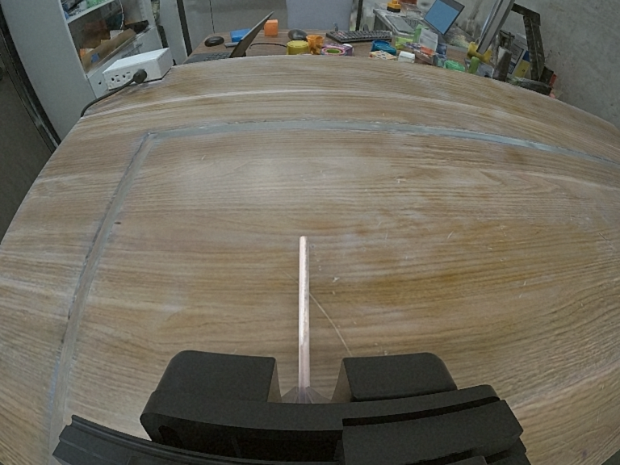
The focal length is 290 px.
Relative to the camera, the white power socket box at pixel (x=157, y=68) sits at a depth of 17 inches.
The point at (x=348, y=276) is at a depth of 9 inches.
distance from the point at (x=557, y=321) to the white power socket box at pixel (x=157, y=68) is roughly 28 inches
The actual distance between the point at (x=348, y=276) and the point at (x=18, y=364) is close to 14 inches.
